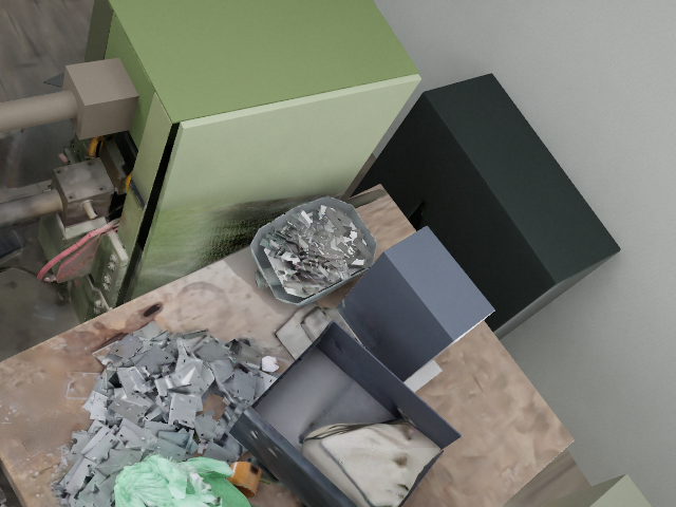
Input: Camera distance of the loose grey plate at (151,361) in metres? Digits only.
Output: 1.68
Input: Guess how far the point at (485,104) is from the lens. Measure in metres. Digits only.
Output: 2.51
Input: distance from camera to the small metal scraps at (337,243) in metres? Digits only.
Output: 1.99
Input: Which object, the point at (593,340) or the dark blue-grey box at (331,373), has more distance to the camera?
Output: point at (593,340)
